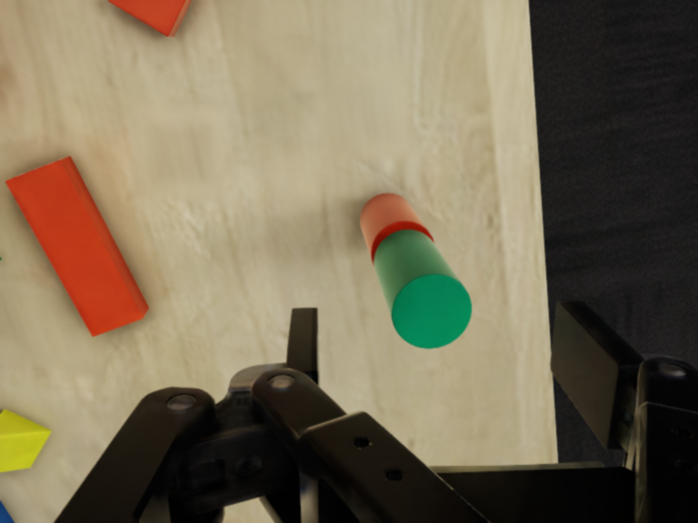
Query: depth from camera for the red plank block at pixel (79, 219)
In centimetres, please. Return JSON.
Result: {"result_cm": 31}
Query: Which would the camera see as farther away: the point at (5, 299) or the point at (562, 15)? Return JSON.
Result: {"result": "point at (562, 15)"}
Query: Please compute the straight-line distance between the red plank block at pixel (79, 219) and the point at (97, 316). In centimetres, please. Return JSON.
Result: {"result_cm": 5}
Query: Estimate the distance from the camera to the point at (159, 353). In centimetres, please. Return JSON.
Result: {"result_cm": 35}
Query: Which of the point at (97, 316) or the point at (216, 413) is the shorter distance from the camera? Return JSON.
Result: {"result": "point at (216, 413)"}
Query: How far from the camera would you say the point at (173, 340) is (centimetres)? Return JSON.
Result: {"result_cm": 35}
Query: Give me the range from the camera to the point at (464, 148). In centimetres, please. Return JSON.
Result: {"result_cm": 33}
